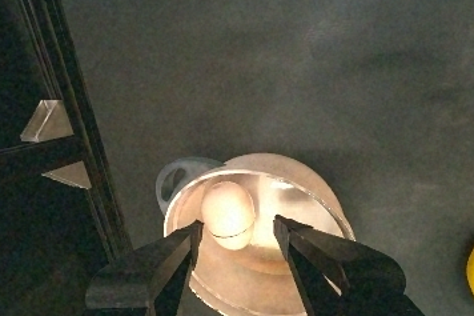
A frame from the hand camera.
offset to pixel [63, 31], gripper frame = 130 millimeters to the left, 121 millimeters up, 79 millimeters forward.
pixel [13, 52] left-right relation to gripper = Left.
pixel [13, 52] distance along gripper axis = 68 millimeters.
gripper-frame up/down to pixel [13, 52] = 106 millimeters up.
